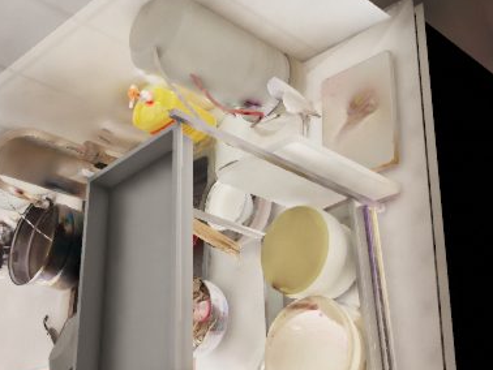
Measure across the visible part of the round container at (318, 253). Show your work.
Physical size ≈ 17.3 cm
Edge pixels: (261, 252), (353, 252)
Size in the image = 353 - 261 = 92 px
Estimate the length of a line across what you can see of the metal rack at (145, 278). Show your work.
Physical size ≈ 53.3 cm
Edge pixels: (81, 260), (384, 281)
Size in the image = √((384 - 81)² + (281 - 260)²) = 304 px
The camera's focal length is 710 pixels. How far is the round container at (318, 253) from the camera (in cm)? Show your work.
Distance = focal length · physical size / size in the image = 710 · 17.3 / 92 = 133.5 cm
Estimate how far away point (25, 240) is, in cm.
222.4
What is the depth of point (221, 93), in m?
1.563
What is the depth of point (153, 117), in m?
1.782
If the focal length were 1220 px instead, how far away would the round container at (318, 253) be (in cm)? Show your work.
Distance = focal length · physical size / size in the image = 1220 · 17.3 / 92 = 229.4 cm
